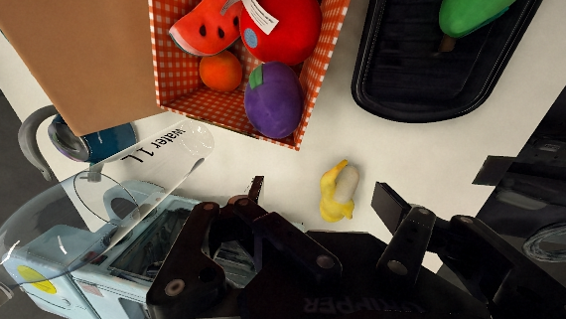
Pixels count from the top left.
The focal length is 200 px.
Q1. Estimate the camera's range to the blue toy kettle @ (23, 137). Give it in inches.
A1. Roughly 10.6 in.

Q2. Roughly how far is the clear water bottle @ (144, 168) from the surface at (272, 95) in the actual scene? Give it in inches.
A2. Roughly 6.5 in.

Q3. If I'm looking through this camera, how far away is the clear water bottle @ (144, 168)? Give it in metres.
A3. Roughly 0.221 m.

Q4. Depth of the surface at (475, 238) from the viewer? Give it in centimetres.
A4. Roughly 9.7 cm.

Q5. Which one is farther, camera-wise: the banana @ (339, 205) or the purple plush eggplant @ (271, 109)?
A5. The banana.

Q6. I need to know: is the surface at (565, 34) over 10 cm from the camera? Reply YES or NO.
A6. YES.

